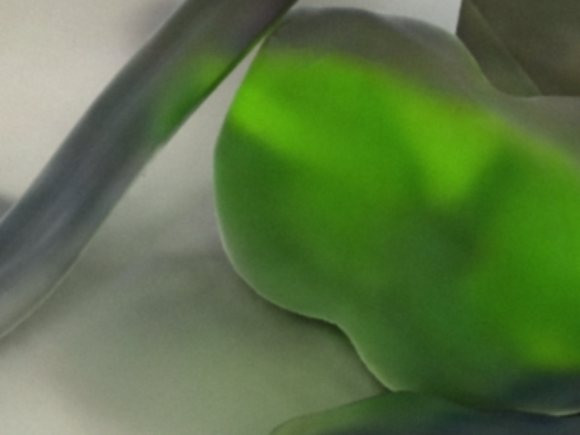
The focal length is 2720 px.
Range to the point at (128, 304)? From where the picture was taken, the point at (128, 304) is about 454 millimeters away.
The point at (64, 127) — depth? The camera is separated from the point at (64, 127) by 487 millimeters.
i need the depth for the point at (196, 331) From where the picture was taken, the point at (196, 331) is about 451 millimeters away.
